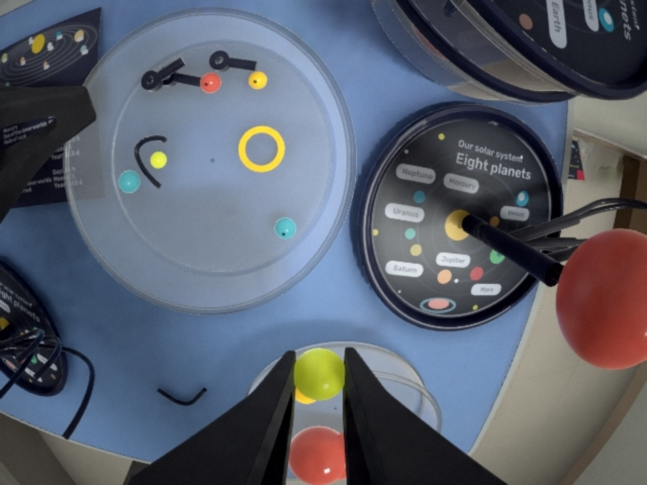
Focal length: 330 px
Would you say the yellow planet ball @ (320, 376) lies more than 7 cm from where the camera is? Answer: Yes.
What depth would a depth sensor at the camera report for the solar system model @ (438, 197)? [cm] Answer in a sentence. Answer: Its depth is about 15.5 cm.
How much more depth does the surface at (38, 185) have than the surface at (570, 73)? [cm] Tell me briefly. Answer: Estimated 7.5 cm.
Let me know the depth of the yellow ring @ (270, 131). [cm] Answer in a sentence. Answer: That's 13.8 cm.
